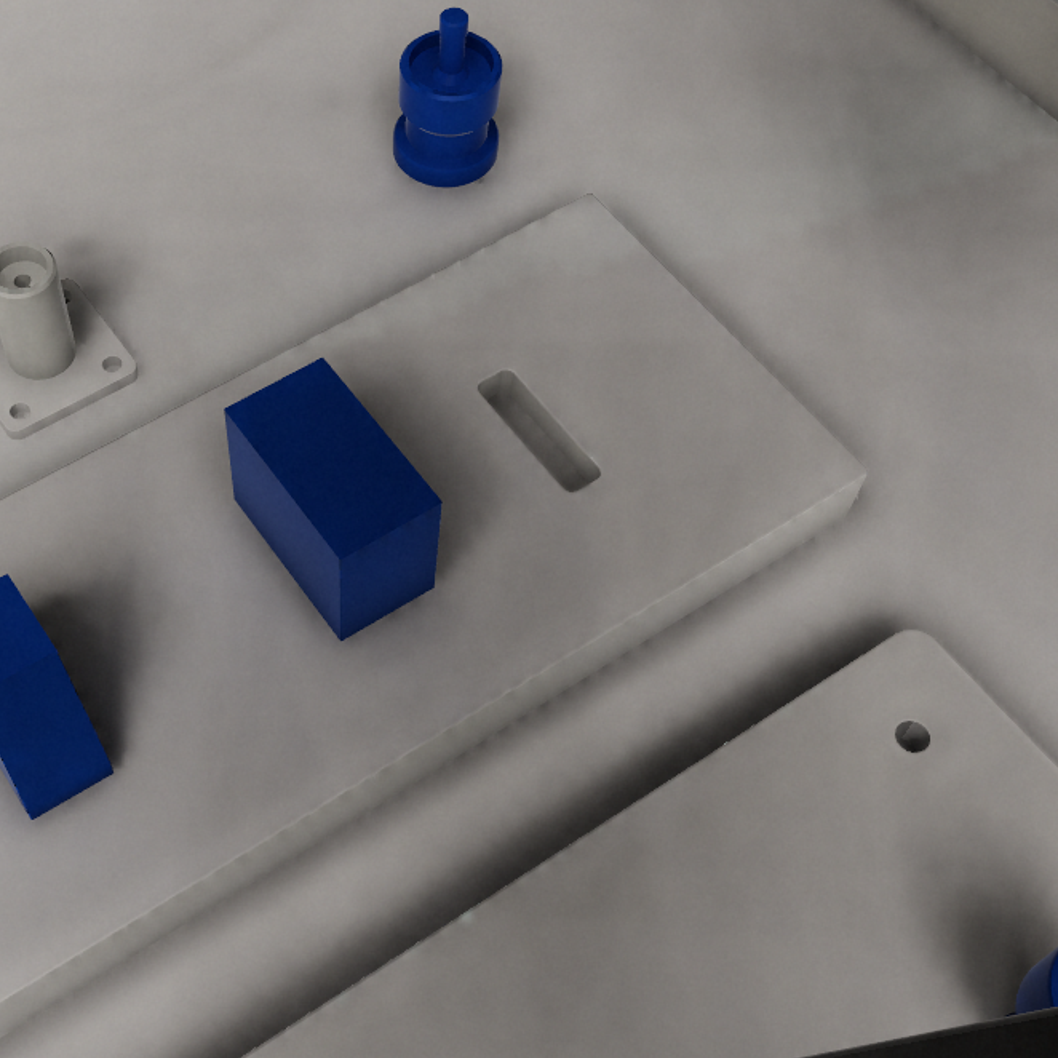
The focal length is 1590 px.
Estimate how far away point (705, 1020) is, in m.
0.144
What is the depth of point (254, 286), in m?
0.197
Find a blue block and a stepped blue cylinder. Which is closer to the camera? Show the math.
Blue block: at (19, 692), depth: about 14.4 cm
Stepped blue cylinder: at (454, 143), depth: about 19.9 cm
Compare the depths: 14.4 < 19.9
Answer: blue block
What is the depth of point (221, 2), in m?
0.222
